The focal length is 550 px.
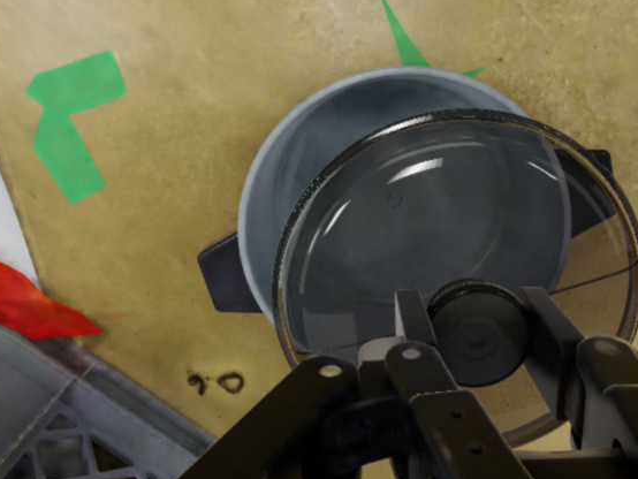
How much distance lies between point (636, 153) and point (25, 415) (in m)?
0.307

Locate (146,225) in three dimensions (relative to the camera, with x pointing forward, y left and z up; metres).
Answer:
(0.273, 0.084, 0.007)

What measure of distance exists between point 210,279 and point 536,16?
0.178m

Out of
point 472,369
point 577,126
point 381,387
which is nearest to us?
point 381,387

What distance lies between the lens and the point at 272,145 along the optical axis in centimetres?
19.6

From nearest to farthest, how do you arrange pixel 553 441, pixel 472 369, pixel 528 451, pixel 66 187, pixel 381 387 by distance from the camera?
pixel 528 451, pixel 381 387, pixel 472 369, pixel 66 187, pixel 553 441

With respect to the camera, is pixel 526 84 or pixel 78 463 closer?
pixel 526 84

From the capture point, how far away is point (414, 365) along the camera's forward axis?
11.5 centimetres

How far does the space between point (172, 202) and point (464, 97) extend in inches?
5.73

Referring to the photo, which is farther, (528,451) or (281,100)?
(281,100)

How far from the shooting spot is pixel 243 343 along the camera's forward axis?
11.42 inches

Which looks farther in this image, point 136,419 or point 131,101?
point 136,419

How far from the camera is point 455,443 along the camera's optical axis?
8.5cm

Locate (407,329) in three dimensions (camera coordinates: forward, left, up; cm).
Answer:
(13.7, -2.2, -2.3)

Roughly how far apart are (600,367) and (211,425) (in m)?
0.241

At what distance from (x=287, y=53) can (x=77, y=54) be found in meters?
0.094

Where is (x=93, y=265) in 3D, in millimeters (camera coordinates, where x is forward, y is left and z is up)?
(281, 112, -13)

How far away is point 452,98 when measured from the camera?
0.238 meters

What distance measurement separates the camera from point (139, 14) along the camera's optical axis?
0.791ft

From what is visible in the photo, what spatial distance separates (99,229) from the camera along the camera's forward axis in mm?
275

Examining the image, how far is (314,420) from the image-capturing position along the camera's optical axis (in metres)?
0.105

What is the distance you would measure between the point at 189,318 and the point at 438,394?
20.9 cm

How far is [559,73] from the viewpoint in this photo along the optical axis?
236mm
